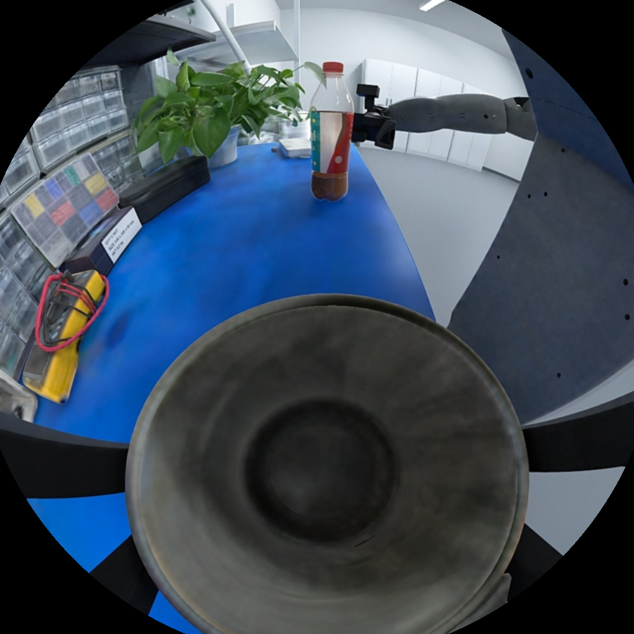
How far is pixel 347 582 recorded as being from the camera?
0.120 feet

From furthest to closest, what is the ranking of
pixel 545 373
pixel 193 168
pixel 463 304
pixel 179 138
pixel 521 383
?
pixel 193 168 > pixel 179 138 > pixel 463 304 > pixel 521 383 > pixel 545 373

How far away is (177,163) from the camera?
0.379 metres

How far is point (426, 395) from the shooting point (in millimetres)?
62

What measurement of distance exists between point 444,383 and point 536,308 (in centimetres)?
18.4

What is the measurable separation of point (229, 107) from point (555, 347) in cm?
59.8

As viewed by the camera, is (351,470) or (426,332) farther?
(351,470)

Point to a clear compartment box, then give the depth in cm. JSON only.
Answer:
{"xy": [81, 192], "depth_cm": 21.4}

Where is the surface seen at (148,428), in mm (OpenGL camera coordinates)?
(-29, -19, -30)

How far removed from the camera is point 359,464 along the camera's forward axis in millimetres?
106

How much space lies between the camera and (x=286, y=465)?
0.106 meters

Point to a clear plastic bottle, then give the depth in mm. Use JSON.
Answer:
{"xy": [335, 115], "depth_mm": 234}

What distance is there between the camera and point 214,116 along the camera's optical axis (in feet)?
1.028

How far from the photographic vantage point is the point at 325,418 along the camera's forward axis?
12.1 centimetres

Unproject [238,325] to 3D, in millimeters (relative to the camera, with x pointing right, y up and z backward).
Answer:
(-15, -2, -44)

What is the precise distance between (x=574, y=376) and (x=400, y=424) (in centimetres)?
15.5

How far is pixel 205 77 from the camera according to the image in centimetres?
26.5

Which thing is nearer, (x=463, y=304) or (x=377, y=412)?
(x=377, y=412)

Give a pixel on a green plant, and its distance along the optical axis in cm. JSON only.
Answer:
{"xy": [210, 125], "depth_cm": 32.5}

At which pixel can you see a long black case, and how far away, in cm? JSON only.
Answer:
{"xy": [168, 179], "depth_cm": 33.9}

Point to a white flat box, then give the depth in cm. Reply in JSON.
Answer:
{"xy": [294, 151], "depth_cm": 51.5}

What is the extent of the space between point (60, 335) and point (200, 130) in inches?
16.93
